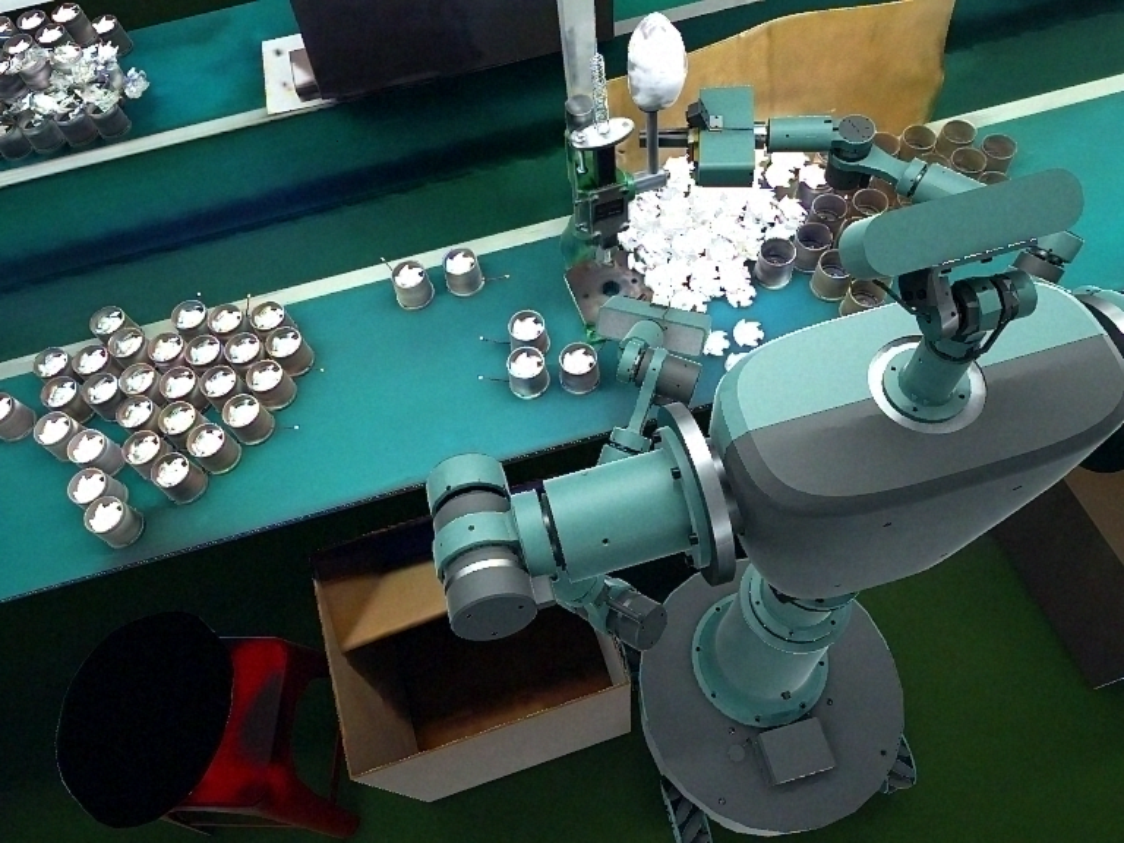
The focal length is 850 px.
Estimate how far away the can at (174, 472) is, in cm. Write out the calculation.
Actual size ≈ 8.4 cm
Edge pixels: (159, 458), (200, 498)
Size in the image = sqrt((200 - 159)^2 + (498 - 458)^2) = 57 px
Depth = focal length * actual size / size in the image = 850 * 8.4 / 57 = 125.3 cm
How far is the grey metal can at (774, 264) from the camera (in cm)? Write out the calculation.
Actual size ≈ 8.4 cm
Edge pixels: (767, 289), (783, 238)
Size in the image = sqrt((783 - 767)^2 + (289 - 238)^2) = 53 px
Depth = focal length * actual size / size in the image = 850 * 8.4 / 53 = 134.7 cm
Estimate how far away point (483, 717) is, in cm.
183.7
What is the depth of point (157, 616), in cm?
151.9
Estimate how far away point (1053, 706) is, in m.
1.77
